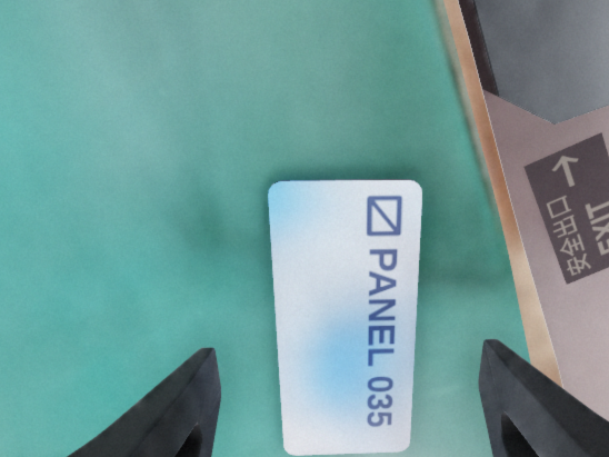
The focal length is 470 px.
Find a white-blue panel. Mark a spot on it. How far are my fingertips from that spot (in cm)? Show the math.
Where the fingertips would meet: pixel (351, 365), depth ≈ 10.5 cm
White-blue panel: pixel (331, 295), depth ≈ 11.8 cm
Forward = object depth - fingertip depth = 11.8 - 10.5 = 1.3 cm
Right of the fingertips ≈ -0.5 cm
Down from the fingertips ≈ -1.2 cm
Distance = sqrt(forward^2 + right^2 + down^2) = sqrt(1.3^2 + (-0.5)^2 + (-1.2)^2) = 1.8 cm
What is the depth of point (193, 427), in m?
0.090
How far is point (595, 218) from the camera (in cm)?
93.5
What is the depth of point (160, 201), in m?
0.111
